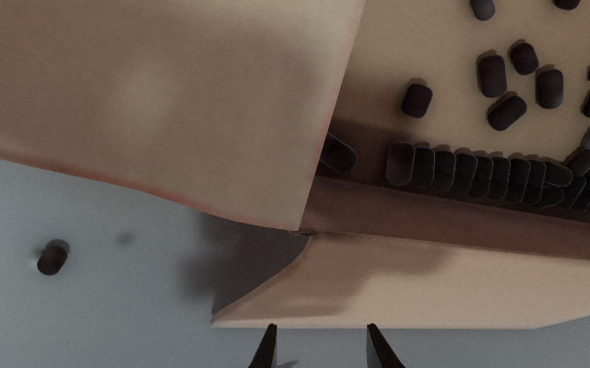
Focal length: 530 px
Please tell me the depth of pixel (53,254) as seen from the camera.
308 mm
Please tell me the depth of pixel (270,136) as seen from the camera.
214 mm
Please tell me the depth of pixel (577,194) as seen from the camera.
398 mm
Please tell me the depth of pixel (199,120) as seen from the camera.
208 mm
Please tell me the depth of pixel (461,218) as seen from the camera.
330 mm
